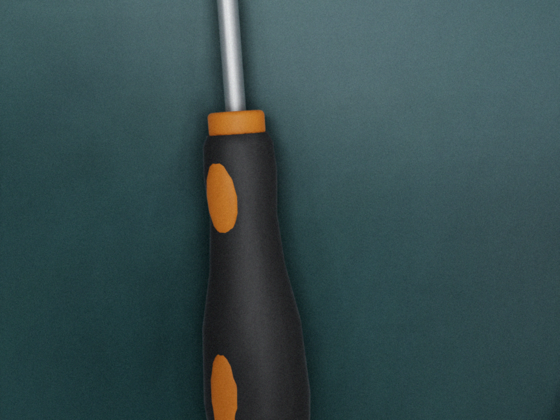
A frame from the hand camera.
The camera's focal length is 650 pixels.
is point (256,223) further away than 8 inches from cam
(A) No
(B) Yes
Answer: A
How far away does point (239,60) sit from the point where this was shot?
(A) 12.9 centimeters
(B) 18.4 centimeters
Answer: A
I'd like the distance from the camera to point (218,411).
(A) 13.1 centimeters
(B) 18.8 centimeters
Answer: A
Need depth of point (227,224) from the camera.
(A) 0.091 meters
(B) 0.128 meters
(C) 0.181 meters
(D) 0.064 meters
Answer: B
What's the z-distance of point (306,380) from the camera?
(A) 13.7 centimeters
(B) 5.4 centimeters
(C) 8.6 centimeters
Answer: A
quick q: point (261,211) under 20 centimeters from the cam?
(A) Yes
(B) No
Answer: A
